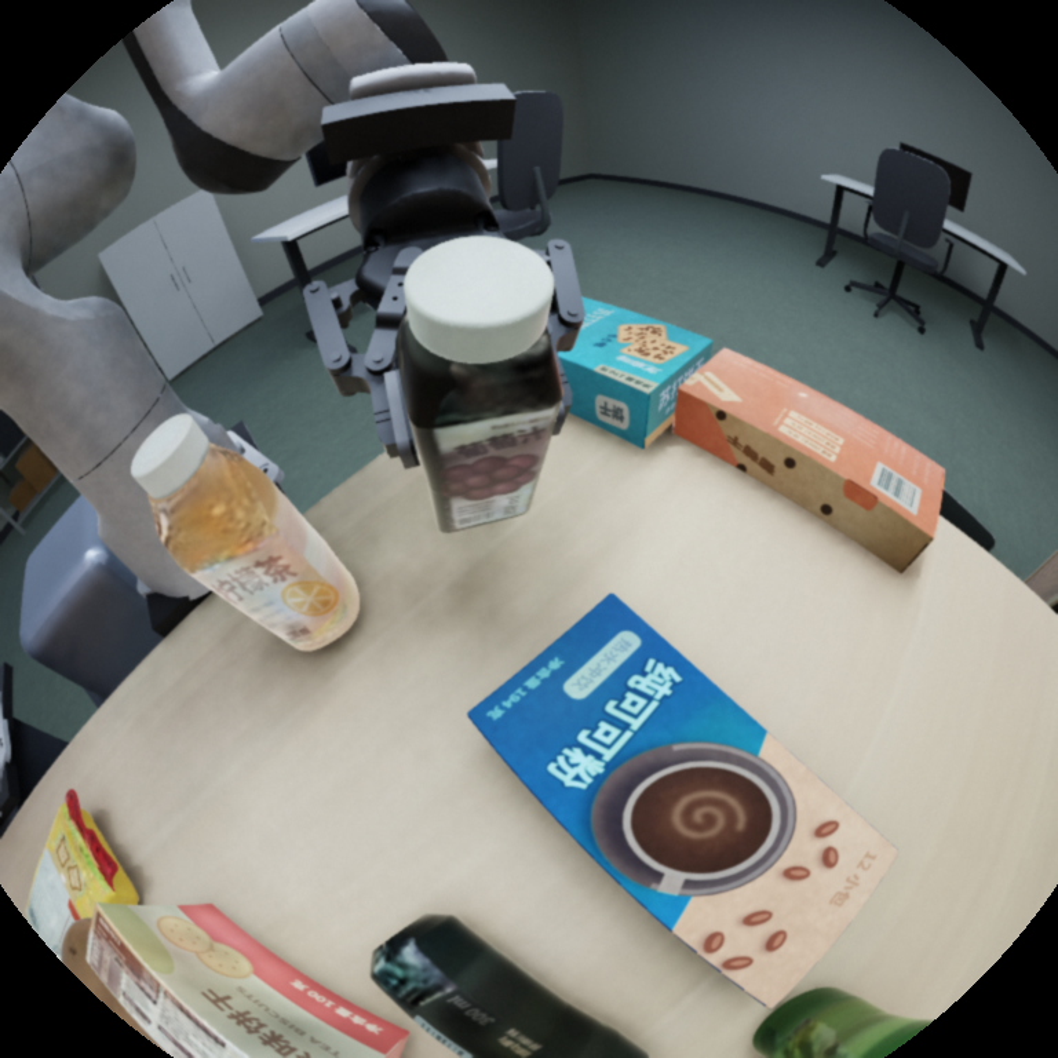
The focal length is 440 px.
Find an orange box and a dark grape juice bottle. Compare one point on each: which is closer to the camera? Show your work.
Orange box: at (765, 405), depth ~ 29.0 cm
Dark grape juice bottle: at (470, 459), depth ~ 16.6 cm
Compare the depths: 16.6 < 29.0
Closer to the camera: dark grape juice bottle
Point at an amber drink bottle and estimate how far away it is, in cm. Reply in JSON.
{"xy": [306, 599], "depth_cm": 22.3}
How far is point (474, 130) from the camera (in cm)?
14.9
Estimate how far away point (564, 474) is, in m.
0.33
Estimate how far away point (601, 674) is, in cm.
19.1
